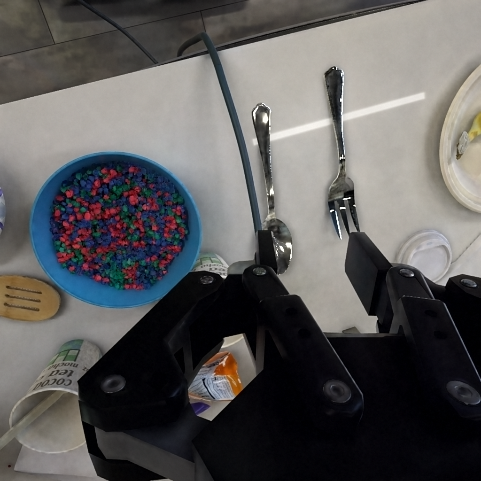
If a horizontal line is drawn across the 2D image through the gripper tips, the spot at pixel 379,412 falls below it.
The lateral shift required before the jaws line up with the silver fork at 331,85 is 3.2 inches to the right.
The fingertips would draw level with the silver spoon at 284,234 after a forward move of 11.4 inches.
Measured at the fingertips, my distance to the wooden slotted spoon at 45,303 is 15.8 inches.
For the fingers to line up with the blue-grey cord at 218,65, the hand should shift 2.1 inches to the left.
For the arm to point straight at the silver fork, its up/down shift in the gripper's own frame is 2.6 inches up.
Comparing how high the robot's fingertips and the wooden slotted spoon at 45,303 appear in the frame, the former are higher.
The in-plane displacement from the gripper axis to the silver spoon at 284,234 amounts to 1.2 inches to the right and 4.7 inches down.
